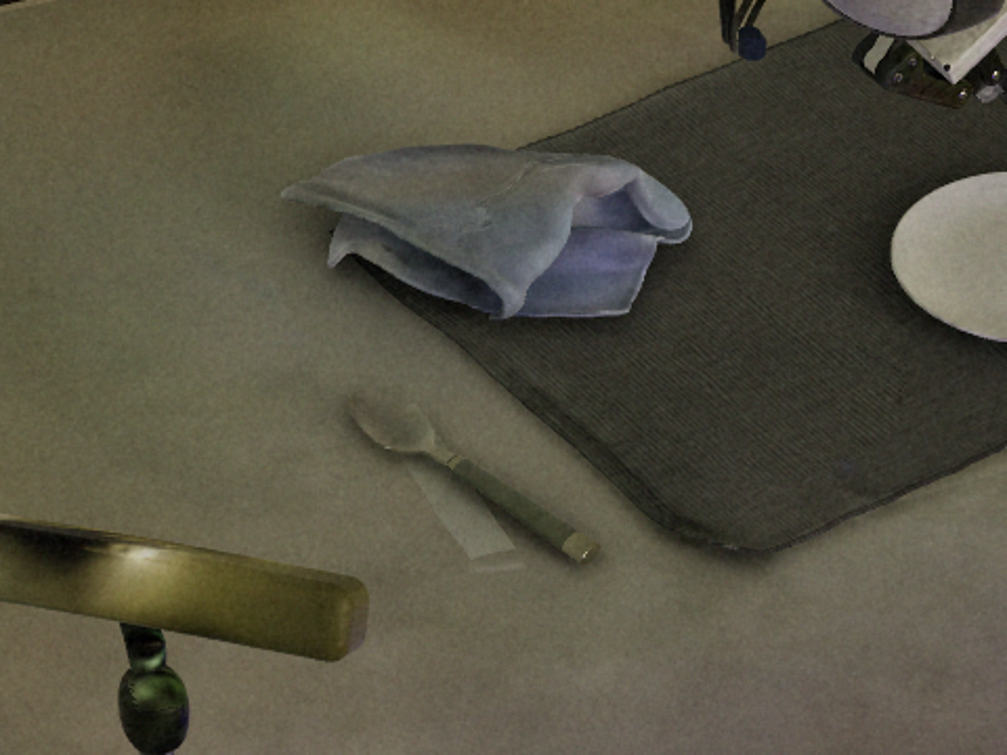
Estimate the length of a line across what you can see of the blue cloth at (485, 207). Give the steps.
Actual size ≈ 8.9 cm
Endpoints: (476, 310), (491, 146)
Size in pixels = √((491 - 476)² + (310 - 146)²) = 165 px
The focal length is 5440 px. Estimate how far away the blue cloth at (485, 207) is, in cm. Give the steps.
Depth = focal length · actual size / size in pixels = 5440 · 8.9 / 165 = 293.4 cm
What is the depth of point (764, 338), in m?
2.739
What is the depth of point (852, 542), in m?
2.623
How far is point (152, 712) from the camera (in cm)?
213.0
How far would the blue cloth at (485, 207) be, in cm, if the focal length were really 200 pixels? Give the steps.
Depth = focal length · actual size / size in pixels = 200 · 8.9 / 165 = 10.8 cm
